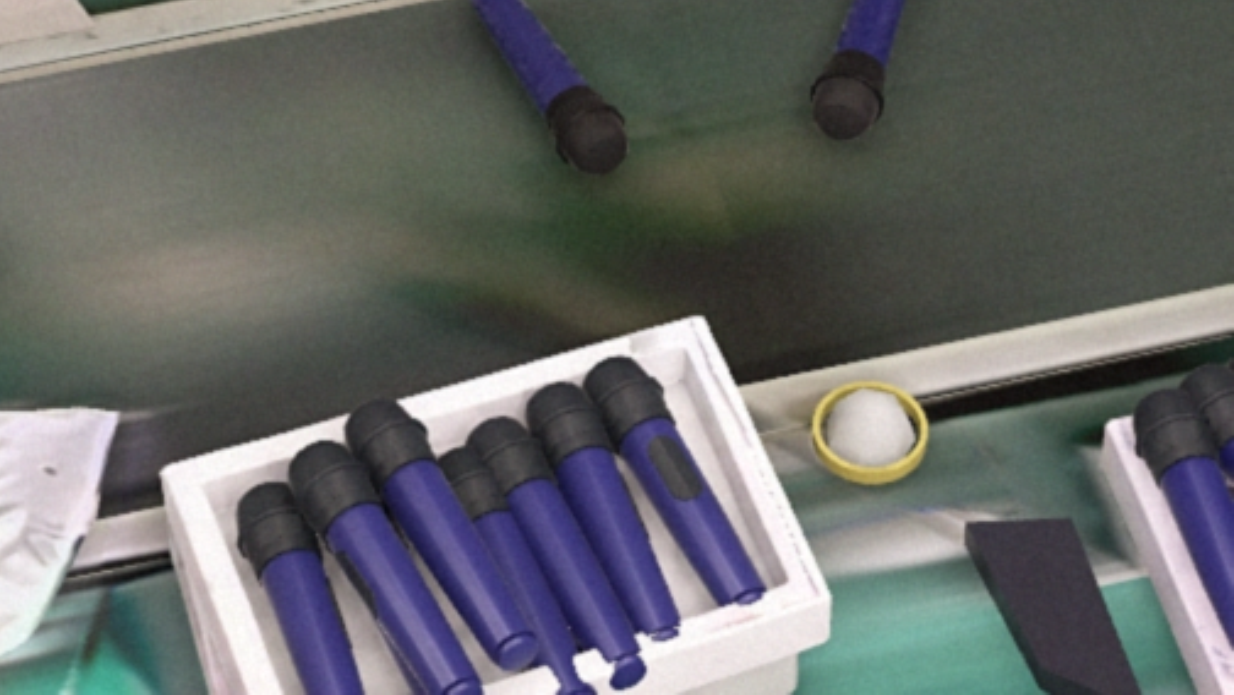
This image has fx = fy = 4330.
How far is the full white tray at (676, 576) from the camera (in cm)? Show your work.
Real size ≈ 35.9 cm
Opposite edges: (210, 626), (778, 481)
Size in pixels = √((778 − 210)² + (626 − 481)²) = 586 px
Distance = focal length × real size ÷ size in pixels = 4330 × 35.9 ÷ 586 = 265.3 cm
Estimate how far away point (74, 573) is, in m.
2.744
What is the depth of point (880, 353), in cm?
285.4
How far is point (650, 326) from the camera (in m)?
2.879
